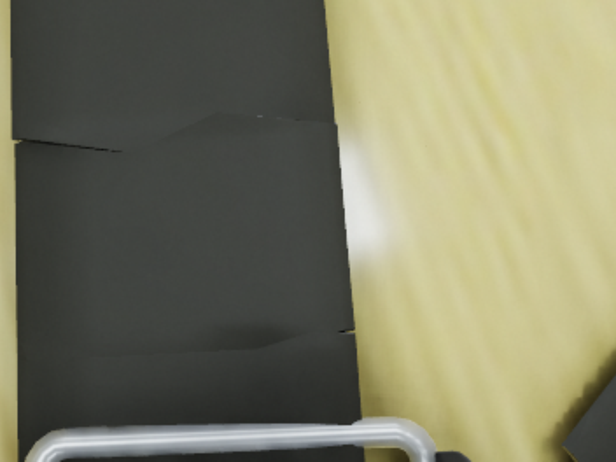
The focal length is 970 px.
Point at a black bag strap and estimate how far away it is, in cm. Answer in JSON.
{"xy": [125, 56], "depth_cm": 11.4}
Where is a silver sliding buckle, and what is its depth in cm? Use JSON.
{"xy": [284, 433], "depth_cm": 10.4}
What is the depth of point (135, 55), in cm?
11.4
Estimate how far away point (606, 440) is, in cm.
10.8
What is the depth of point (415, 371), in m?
0.117
